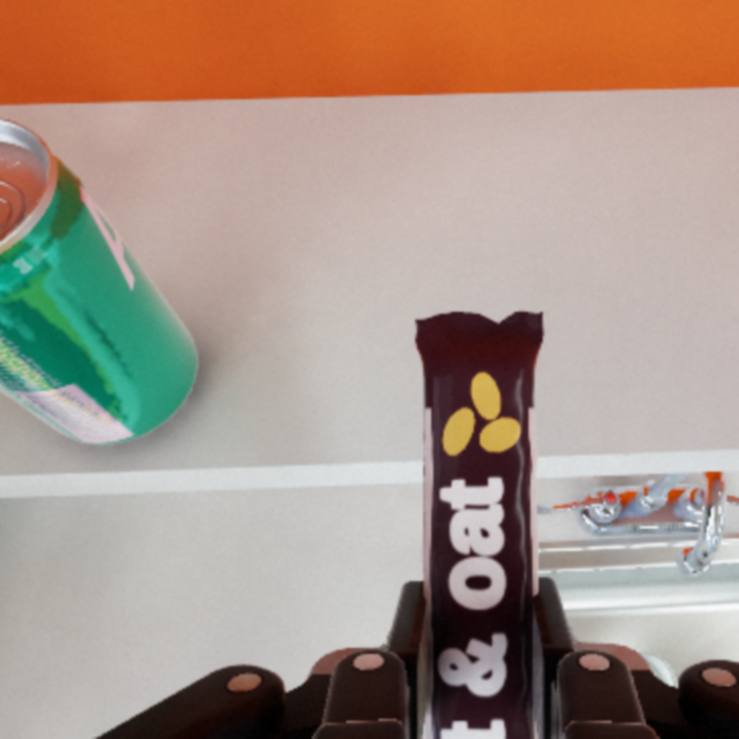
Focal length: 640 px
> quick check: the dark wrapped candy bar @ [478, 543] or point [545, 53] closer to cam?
The dark wrapped candy bar @ [478, 543] is the nearer one.
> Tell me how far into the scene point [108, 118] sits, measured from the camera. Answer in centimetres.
Somewhere near 34.4 cm.
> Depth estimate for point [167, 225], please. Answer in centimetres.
30.5 cm.
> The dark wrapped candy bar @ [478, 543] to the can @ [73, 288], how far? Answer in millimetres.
The distance is about 128 mm.
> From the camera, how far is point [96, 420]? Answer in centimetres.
About 23.0 cm from the camera.
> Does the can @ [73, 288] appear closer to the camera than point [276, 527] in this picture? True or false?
true
